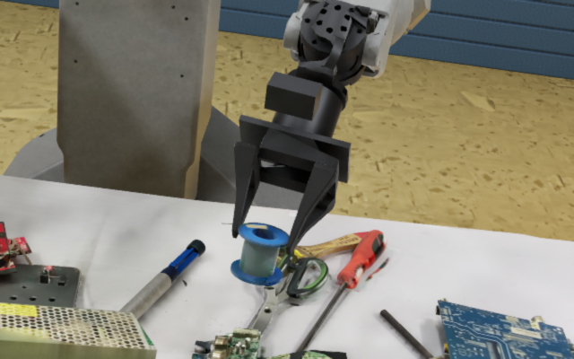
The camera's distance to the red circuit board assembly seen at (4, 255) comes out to 105.8 centimetres.
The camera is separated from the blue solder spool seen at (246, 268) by 96.7 centimetres.
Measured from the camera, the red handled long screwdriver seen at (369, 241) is 117.9 centimetres away.
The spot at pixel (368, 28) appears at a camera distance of 111.7 centimetres.
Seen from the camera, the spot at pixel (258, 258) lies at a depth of 95.9 centimetres.
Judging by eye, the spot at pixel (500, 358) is 102.0 centimetres from the camera.
